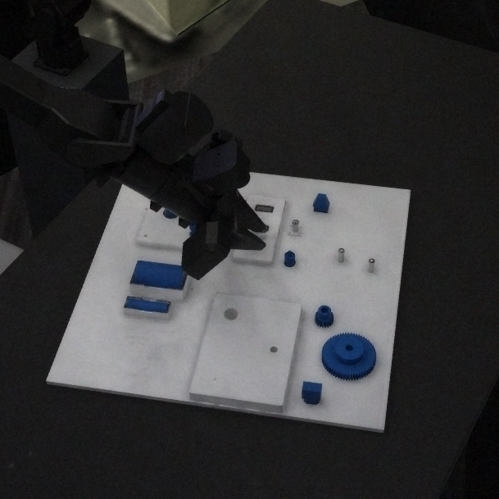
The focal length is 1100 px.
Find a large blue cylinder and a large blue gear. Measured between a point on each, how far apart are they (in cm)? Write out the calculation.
Large blue cylinder: pixel (142, 270), depth ~ 133.1 cm
Large blue gear: pixel (349, 354), depth ~ 124.6 cm
Offset in the image plane ~ 25.6 cm
Depth offset = 133.1 - 124.6 = 8.5 cm
Straight-line distance = sqrt(offset in the image plane**2 + depth offset**2) = sqrt(25.6**2 + 8.5**2) = 27.0 cm
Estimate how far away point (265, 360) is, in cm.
125.2
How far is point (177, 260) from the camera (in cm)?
138.7
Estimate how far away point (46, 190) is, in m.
1.832
